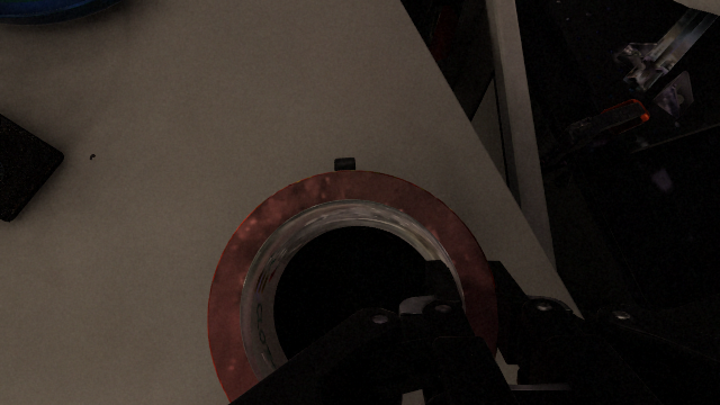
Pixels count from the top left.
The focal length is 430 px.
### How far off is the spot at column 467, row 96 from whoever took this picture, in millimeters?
637mm

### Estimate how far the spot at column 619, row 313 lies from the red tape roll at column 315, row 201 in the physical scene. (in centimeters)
9.9cm

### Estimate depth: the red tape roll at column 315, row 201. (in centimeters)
15.5cm

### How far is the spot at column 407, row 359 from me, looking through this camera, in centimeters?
11.7cm

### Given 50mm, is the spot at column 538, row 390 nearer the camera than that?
No

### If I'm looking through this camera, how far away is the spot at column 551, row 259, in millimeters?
358mm

